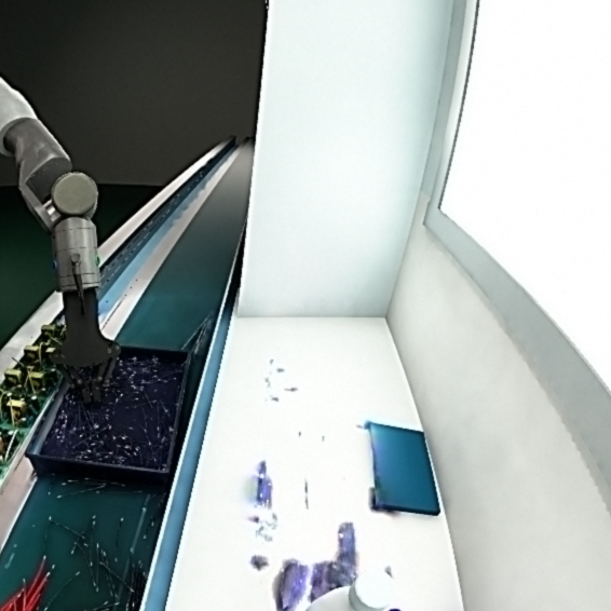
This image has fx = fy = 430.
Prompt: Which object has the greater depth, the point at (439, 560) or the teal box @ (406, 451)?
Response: Of the point at (439, 560) and the teal box @ (406, 451), the one farther from the camera is the teal box @ (406, 451).

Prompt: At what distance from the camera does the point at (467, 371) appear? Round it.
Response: The point at (467, 371) appears at a camera distance of 0.62m.

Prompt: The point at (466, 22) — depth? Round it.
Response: The distance between the camera and the point at (466, 22) comes out to 0.68m.

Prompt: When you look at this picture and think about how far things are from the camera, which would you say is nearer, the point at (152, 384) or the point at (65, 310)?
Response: Checking the point at (152, 384) against the point at (65, 310), the one with less depth is the point at (65, 310).

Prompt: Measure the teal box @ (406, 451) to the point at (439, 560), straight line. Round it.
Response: distance from the teal box @ (406, 451) to the point at (439, 560) is roughly 0.19m

